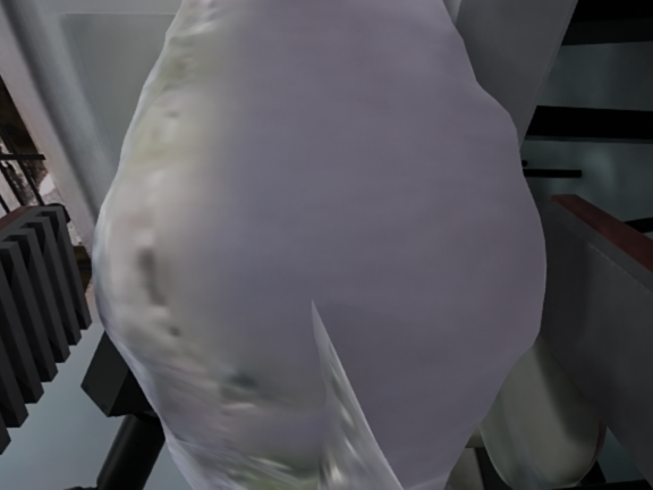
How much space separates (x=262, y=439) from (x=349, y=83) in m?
0.05

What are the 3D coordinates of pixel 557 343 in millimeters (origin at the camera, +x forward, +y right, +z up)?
(67, 32, -14)

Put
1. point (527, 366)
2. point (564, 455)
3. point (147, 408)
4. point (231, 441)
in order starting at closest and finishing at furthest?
point (231, 441) < point (147, 408) < point (564, 455) < point (527, 366)

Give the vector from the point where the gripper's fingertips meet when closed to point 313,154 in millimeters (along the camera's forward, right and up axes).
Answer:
(-20, 2, 13)

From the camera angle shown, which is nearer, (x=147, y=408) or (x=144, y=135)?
(x=144, y=135)

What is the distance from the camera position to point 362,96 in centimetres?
6.7

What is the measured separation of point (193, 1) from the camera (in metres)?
0.09

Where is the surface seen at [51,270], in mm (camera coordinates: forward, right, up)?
(67, -38, -3)

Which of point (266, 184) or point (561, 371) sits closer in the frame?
point (266, 184)

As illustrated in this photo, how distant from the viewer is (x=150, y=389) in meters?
0.07

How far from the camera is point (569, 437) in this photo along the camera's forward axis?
2.062ft

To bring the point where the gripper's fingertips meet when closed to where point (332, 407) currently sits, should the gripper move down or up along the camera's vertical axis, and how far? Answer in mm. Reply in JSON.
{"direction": "down", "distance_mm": 16}

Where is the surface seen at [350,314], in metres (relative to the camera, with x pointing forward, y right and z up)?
(0.049, 0.002, -0.007)

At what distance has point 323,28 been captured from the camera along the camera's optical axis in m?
0.08

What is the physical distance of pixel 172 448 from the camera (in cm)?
9.2

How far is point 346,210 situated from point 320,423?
0.095 ft

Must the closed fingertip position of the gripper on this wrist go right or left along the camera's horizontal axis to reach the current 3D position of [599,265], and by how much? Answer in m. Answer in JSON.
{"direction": "right", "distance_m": 0.035}

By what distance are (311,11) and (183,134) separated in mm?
37

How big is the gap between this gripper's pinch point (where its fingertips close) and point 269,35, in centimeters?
3.6

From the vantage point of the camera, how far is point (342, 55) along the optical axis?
74 mm

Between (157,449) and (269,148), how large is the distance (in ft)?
1.51

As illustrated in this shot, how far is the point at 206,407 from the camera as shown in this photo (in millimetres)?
65

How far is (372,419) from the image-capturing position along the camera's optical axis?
0.06m

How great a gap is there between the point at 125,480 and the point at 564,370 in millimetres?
553

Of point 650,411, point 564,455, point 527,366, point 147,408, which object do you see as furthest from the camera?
point 527,366

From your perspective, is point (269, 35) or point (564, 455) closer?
point (269, 35)
